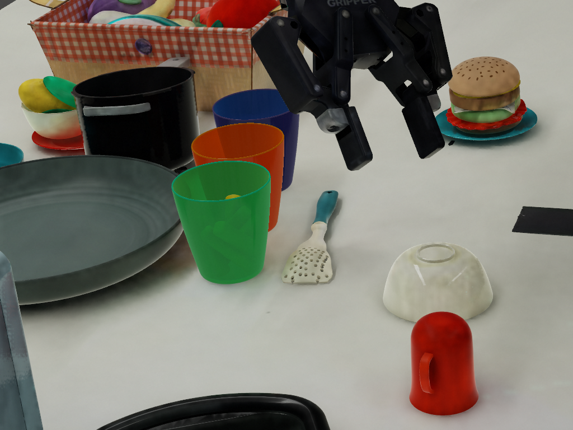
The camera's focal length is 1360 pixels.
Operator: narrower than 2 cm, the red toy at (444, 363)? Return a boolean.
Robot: false
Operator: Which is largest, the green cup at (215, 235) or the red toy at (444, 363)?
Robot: The green cup, by longest dimension.
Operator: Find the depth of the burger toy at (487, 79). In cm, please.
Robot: Approximately 125.6 cm.
